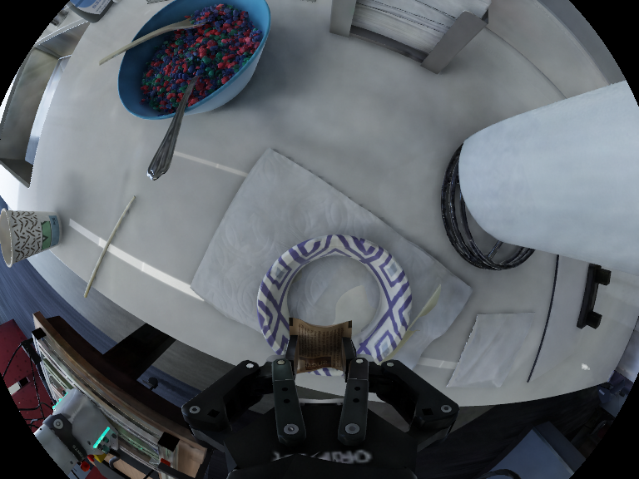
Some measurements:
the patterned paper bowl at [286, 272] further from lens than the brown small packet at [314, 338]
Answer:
yes
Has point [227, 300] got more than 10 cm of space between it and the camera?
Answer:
yes
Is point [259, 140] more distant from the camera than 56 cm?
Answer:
no
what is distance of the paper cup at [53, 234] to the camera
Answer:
approximately 21.3 cm
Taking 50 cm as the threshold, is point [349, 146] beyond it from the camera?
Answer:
no
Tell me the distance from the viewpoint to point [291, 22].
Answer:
approximately 20.3 cm
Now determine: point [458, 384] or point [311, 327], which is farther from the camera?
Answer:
point [458, 384]
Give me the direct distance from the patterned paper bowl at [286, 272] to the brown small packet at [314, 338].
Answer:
approximately 6.9 cm
